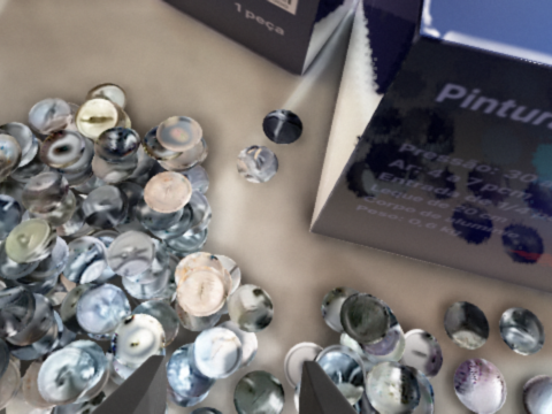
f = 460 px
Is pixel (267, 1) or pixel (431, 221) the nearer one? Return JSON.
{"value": "pixel (431, 221)"}
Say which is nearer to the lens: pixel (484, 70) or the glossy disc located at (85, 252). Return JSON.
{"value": "pixel (484, 70)"}
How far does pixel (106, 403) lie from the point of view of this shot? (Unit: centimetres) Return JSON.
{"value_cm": 7.8}
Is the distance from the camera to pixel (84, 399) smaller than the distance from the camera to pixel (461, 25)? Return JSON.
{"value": false}
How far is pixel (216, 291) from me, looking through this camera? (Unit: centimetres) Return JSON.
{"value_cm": 18.4}
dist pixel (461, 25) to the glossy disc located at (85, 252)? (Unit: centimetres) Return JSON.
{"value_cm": 16.3}
